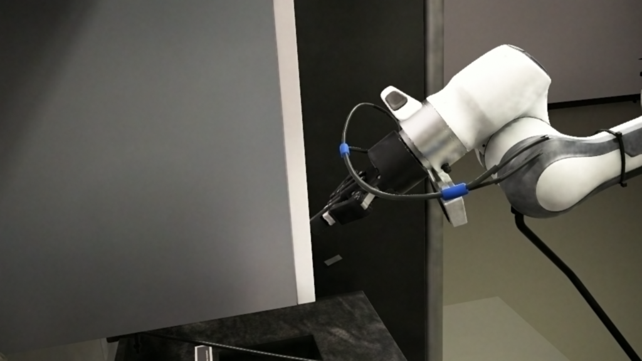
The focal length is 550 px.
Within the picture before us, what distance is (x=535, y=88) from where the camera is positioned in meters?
0.654

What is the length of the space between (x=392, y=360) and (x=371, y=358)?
4.7 centimetres

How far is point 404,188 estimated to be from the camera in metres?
0.706

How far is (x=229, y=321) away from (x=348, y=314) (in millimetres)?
312

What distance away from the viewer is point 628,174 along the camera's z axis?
0.630 metres

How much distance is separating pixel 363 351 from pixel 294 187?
0.834m

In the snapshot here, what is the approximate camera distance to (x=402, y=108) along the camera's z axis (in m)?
0.705

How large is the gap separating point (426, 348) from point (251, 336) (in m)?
0.660

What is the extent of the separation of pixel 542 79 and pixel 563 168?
0.118 m

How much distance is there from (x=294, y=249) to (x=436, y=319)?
1265 millimetres

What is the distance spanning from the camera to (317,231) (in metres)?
0.751

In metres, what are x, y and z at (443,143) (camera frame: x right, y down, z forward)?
(0.150, -0.045, 0.668)

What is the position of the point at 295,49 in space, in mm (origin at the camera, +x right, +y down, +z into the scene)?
(-23, -119, 499)

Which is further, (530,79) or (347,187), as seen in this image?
(347,187)

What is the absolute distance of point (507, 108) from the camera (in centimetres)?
65.7

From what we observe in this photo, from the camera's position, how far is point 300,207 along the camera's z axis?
0.542m

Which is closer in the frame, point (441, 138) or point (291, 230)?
point (291, 230)

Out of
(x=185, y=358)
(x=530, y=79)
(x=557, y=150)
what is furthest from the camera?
(x=185, y=358)

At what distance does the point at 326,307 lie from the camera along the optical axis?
1461 millimetres

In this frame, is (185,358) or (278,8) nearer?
(278,8)

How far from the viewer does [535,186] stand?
0.608m

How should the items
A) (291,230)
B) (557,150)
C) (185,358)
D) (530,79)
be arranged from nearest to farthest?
(291,230) → (557,150) → (530,79) → (185,358)

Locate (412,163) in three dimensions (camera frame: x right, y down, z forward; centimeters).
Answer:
(11.5, -2.2, 68.4)
